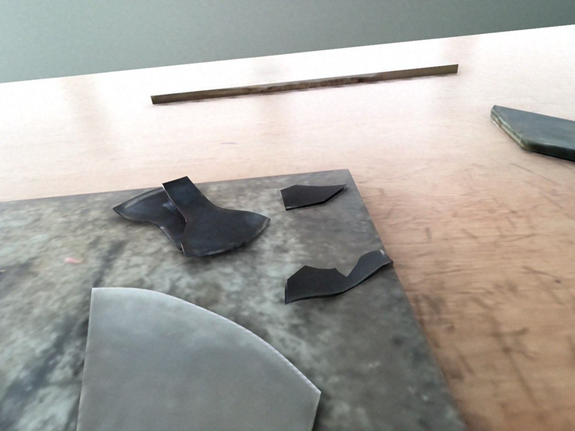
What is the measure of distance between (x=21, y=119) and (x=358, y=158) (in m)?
0.569

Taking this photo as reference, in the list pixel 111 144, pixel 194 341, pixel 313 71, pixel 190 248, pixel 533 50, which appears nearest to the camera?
pixel 194 341

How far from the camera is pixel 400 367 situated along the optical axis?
132 millimetres

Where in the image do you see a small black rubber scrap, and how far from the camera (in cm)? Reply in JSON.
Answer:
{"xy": [295, 200], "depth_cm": 24.1}

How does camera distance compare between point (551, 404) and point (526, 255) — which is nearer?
point (551, 404)

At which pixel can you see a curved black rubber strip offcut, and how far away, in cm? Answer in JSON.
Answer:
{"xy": [319, 287], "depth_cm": 16.4}

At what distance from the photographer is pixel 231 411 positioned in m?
0.118

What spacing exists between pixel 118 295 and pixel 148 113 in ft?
1.425

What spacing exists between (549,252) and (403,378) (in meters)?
0.133

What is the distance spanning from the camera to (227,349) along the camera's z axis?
0.139 meters

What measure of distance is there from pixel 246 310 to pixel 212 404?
4.8 centimetres

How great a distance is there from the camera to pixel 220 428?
113 millimetres

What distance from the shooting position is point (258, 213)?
0.745 feet

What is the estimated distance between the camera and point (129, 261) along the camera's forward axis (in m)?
0.202

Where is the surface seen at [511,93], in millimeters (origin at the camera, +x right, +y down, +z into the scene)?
(297, -162, 465)

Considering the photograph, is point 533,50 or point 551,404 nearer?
point 551,404

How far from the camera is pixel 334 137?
1.253 ft

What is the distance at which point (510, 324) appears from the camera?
0.527ft

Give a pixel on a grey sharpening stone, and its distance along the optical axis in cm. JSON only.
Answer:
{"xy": [537, 134], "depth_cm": 31.4}

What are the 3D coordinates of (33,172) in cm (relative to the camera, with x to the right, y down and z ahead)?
(-26.9, -4.6, 37.1)
